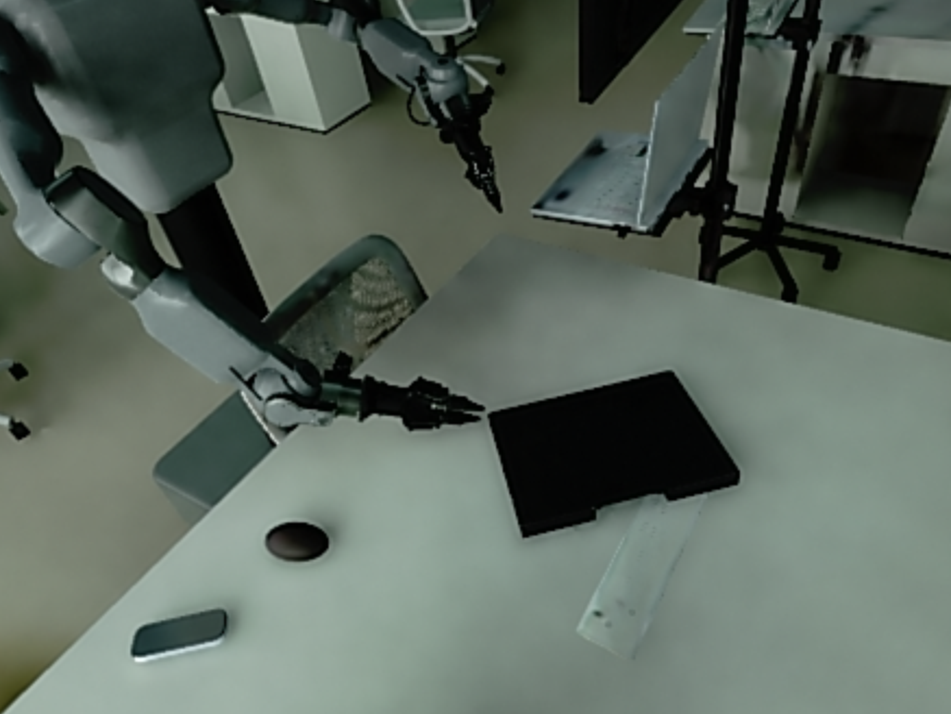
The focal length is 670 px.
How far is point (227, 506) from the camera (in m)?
1.040
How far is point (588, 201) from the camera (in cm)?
133.6
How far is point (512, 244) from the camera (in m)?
1.488
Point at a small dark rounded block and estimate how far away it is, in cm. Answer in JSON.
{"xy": [170, 638], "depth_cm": 87.1}
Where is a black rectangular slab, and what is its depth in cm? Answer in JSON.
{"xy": [682, 451], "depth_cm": 98.8}
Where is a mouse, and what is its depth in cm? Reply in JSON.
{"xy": [294, 540], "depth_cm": 94.2}
